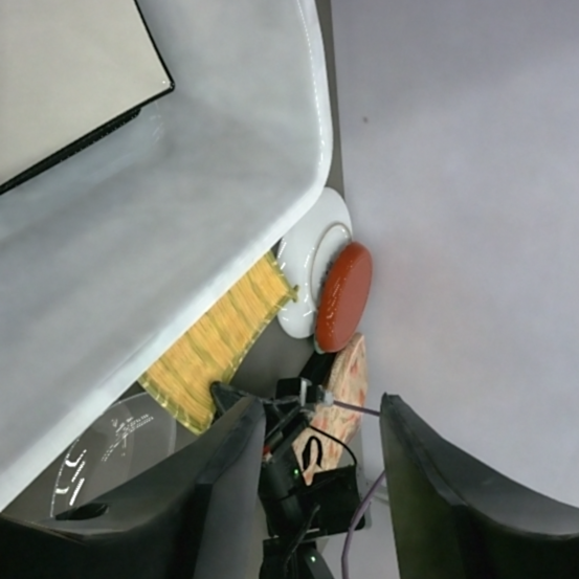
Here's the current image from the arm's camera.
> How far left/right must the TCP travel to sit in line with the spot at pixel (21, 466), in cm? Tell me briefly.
11.9 centimeters left, roughly.
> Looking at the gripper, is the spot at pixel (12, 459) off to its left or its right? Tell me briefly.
Left for the spot at pixel (12, 459).
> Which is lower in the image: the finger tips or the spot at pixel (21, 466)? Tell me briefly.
In the image, the spot at pixel (21, 466) appears lower than the finger tips.
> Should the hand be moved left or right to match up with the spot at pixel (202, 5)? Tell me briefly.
Going by the photo, left.
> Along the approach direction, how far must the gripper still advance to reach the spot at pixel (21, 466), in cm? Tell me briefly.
Estimated 1.2 centimeters.
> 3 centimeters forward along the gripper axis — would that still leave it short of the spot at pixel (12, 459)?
no
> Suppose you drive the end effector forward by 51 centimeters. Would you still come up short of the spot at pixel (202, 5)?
no
